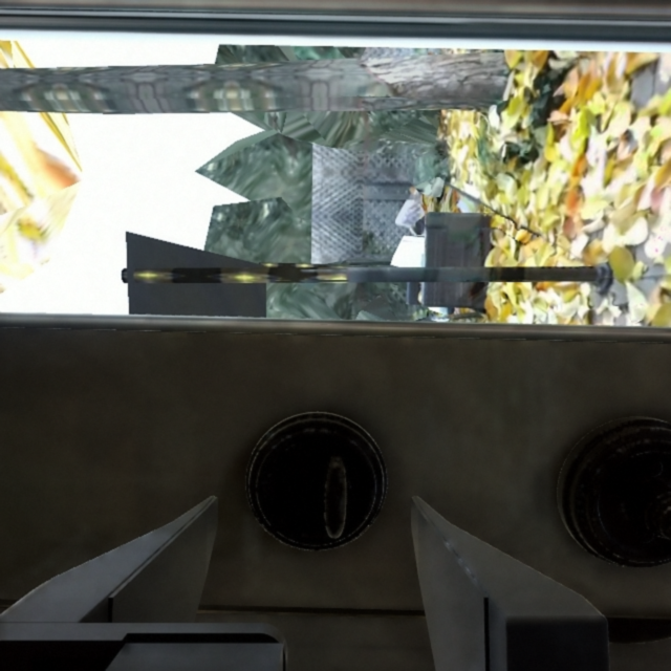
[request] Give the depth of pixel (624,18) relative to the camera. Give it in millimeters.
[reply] roughly 174mm
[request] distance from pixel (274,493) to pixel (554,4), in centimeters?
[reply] roughly 23.2cm
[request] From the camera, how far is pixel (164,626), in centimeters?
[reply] roughly 8.0cm
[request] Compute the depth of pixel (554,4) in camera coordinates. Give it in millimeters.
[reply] roughly 169mm
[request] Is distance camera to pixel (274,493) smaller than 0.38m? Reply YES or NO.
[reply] YES
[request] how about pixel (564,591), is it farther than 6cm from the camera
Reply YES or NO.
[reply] YES
